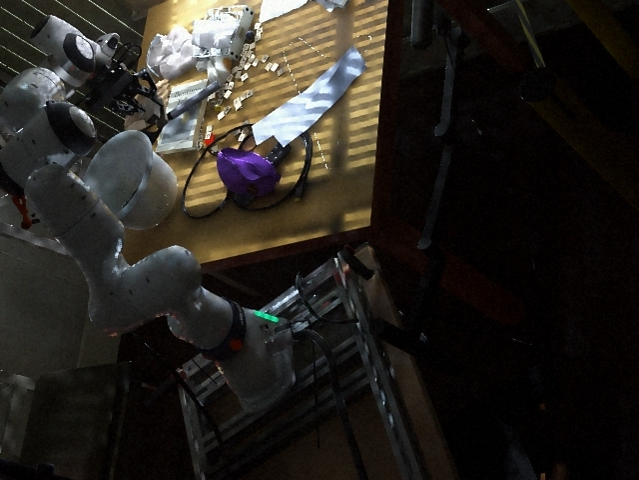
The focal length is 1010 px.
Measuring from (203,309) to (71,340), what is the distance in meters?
1.758

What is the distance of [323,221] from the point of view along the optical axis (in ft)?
7.399

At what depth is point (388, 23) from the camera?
2.376m

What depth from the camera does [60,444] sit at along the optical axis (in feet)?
9.671

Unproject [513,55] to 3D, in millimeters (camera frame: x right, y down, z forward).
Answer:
(570, -541, 2960)

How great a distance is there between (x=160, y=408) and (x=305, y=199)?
56.29 inches

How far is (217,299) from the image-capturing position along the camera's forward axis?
6.657ft

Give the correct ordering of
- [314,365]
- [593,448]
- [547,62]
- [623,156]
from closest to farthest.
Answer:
[623,156] < [314,365] < [593,448] < [547,62]

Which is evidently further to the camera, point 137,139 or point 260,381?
point 137,139

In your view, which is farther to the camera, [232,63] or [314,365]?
[232,63]

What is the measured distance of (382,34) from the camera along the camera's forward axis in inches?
92.94

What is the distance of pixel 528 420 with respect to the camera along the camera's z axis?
2.586 m

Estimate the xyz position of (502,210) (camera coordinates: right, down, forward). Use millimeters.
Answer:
(523, -84, 2879)

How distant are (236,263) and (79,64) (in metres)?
0.635

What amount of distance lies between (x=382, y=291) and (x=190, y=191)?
733 millimetres

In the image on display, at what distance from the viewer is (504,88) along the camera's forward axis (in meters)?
3.039

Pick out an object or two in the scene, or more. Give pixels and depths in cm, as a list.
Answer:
- black cable [308, 164]: 234.4 cm
- large white container [111, 153]: 263.2 cm
- paperback book [175, 138]: 268.4 cm

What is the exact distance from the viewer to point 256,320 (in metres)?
2.084
